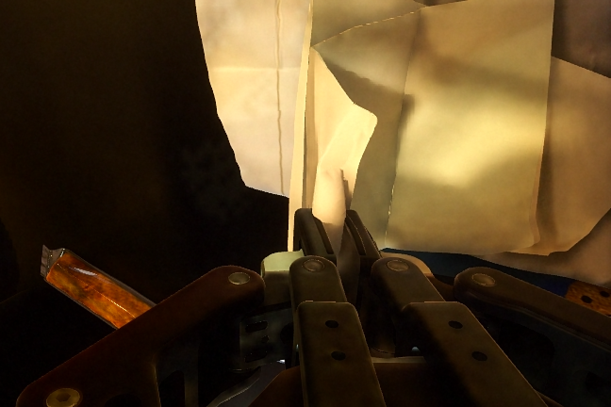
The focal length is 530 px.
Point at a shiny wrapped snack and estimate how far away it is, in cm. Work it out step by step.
Location: (96, 286)
Edges: (80, 305), (102, 270)
Apparent size = √((102 − 80)² + (305 − 270)²) = 41 px
Actual size ≈ 3.3 cm
Distance = focal length × actual size / apparent size = 530 × 3.3 / 41 = 42.7 cm
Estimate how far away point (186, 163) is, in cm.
33.3
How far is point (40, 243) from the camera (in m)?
0.425
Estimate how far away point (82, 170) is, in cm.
36.9
